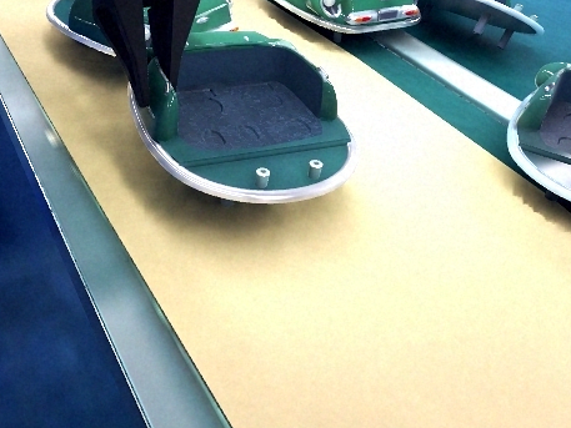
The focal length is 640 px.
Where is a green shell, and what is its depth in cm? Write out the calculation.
Location: (229, 137)
Edges: (135, 124), (337, 111)
Size in the image = √((337 - 135)² + (124 - 111)²) = 202 px
Real size ≈ 14.3 cm
Depth = focal length × real size / size in the image = 640 × 14.3 / 202 = 45.3 cm
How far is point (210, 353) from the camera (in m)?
0.340
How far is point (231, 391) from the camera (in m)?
0.322
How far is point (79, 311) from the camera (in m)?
1.291
